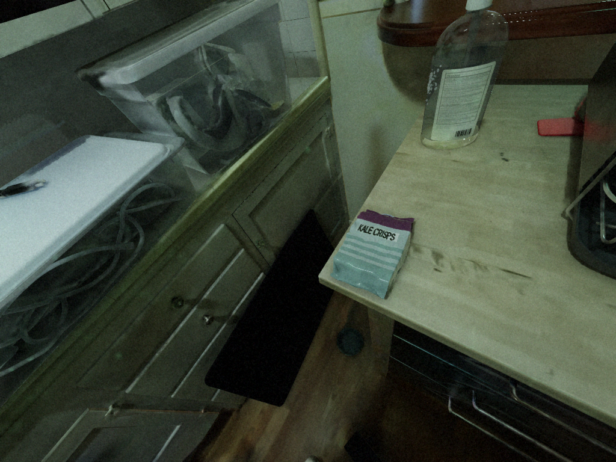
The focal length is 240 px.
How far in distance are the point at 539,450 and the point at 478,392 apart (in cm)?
30.8

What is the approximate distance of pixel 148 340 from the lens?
59.4 centimetres

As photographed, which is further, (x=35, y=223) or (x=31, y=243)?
(x=35, y=223)

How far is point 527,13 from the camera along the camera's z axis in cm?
40.6

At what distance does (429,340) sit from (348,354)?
76.7 cm

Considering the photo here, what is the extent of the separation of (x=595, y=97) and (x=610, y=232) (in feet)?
0.68

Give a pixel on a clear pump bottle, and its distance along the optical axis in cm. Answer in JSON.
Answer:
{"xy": [451, 112], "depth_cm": 41.5}

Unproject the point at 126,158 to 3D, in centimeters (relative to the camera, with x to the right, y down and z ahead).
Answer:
(-37.1, -14.8, 48.7)

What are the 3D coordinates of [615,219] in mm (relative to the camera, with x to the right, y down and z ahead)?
(392, -14, 303)

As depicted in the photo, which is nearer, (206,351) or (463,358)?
(463,358)

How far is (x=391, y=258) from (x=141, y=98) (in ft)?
1.75

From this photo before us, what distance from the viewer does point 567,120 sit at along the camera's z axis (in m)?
0.44

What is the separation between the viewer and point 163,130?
54.0 centimetres

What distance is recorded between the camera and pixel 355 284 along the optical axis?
325 mm

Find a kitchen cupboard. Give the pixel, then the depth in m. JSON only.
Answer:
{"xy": [316, 174], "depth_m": 1.032}

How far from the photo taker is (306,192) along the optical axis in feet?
3.32

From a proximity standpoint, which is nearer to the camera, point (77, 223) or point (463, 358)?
point (77, 223)

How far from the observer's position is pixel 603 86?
0.33m

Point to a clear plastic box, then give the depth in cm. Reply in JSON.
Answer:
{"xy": [199, 94], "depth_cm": 51.1}

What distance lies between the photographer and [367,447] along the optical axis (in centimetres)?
81.4
